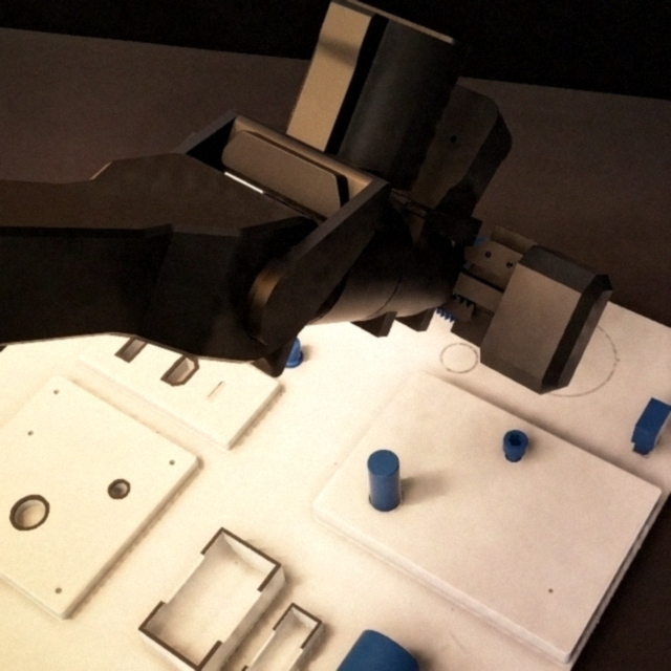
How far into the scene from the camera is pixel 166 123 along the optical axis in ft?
2.544

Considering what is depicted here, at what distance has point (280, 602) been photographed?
52.5 cm

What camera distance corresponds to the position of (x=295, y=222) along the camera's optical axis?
34.7 centimetres

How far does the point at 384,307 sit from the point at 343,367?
16.9cm

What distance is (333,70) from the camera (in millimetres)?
377

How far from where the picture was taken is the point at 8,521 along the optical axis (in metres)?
0.556

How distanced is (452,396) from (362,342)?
74 millimetres

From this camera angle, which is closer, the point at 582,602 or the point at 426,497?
the point at 582,602

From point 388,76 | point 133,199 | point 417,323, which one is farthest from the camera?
point 417,323

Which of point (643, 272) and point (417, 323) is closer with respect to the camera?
point (417, 323)

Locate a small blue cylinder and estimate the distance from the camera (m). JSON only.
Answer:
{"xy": [389, 486], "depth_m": 0.518}

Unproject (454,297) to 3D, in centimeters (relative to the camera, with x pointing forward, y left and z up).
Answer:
(50.5, -5.8, 1.9)

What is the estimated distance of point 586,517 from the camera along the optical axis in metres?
0.526

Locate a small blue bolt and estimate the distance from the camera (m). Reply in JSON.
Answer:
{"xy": [518, 440], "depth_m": 0.546}

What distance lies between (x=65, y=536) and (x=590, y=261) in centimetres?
36.1

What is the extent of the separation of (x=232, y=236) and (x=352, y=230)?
5.8 cm

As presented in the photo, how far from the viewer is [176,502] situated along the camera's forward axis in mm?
565

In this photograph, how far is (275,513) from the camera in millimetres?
557

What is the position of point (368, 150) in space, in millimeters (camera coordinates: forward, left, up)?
(389, -12, 70)
